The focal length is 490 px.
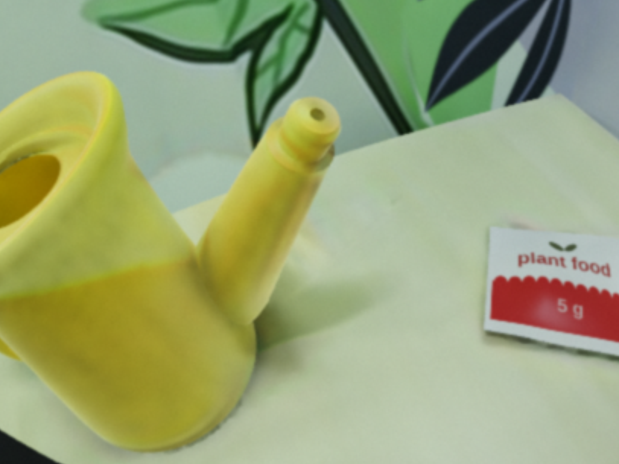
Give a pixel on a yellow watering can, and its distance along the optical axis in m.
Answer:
(105, 276), 0.134 m

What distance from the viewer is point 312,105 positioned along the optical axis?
0.382ft

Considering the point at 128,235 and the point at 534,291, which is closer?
the point at 128,235

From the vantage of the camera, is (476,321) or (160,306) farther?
(476,321)

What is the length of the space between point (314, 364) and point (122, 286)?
9.9cm

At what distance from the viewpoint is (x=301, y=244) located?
257 mm

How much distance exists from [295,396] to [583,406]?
125 millimetres

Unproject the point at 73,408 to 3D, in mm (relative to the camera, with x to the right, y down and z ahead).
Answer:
(-95, 67, 168)

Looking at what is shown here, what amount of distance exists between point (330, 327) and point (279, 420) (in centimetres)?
5.0

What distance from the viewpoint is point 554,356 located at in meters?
0.192

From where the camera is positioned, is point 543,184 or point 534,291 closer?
point 534,291

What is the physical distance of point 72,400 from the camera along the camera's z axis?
160 mm

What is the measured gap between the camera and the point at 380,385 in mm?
197

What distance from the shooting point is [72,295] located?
5.03 inches

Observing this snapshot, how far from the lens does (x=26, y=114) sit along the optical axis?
6.15 inches

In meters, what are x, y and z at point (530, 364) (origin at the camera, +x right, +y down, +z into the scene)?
(0.096, 0.058, 0.192)

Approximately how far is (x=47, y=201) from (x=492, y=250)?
0.202 meters

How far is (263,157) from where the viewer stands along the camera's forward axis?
12.4 centimetres
